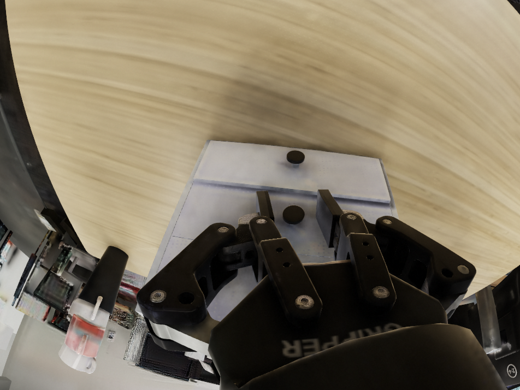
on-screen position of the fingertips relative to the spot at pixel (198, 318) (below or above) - above
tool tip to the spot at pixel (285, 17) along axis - 28 millimetres
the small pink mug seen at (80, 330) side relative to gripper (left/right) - left
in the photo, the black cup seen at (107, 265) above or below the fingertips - below
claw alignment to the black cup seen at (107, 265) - left 300 millimetres; down 230 millimetres
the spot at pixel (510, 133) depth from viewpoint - 154 millimetres
